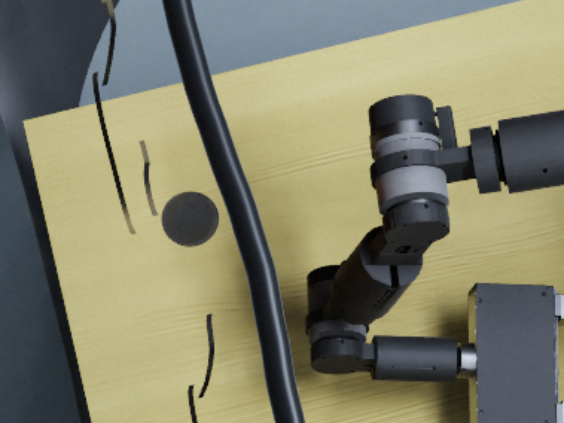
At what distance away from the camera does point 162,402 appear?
452.4 cm

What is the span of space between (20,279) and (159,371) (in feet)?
2.766

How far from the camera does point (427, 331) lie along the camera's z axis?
14.854ft

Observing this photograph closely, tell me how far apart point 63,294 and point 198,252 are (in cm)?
15.1

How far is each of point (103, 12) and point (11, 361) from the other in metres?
0.454

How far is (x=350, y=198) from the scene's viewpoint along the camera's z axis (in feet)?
14.998

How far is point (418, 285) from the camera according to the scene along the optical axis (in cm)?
454.2

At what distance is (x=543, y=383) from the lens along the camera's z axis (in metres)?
4.402

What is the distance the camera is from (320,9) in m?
5.419

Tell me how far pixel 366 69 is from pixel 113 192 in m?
0.304

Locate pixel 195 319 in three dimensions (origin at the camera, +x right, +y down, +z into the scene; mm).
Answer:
(-92, 115, 4546)

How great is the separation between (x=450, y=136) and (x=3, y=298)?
1261 millimetres

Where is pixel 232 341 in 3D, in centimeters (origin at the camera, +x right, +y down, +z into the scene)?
(-5.2, 13.8, 453.7)

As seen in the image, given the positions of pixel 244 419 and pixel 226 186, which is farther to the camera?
pixel 244 419

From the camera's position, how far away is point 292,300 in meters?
4.545

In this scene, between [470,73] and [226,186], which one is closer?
[226,186]

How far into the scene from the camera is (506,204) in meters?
4.559

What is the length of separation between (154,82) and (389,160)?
49.89 inches

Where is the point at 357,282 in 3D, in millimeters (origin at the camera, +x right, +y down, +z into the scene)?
(76, 71, 4263)

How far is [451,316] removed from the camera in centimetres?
453.0
